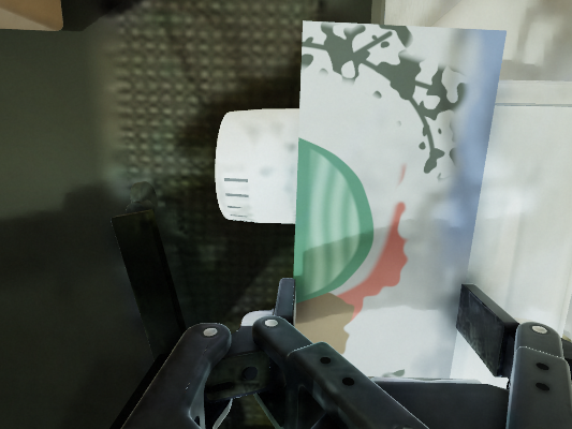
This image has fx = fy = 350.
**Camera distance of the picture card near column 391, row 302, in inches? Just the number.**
6.1

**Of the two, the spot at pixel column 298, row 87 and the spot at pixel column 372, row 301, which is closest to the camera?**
spot at pixel column 372, row 301

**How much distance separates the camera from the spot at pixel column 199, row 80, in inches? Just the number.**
28.8

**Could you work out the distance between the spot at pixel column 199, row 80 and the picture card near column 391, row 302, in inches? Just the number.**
27.4

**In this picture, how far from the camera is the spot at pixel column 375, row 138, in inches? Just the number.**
5.4

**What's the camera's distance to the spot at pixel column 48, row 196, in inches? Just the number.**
31.9

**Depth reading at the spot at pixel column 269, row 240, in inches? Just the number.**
31.5

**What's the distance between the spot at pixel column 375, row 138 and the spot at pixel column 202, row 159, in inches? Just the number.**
26.5

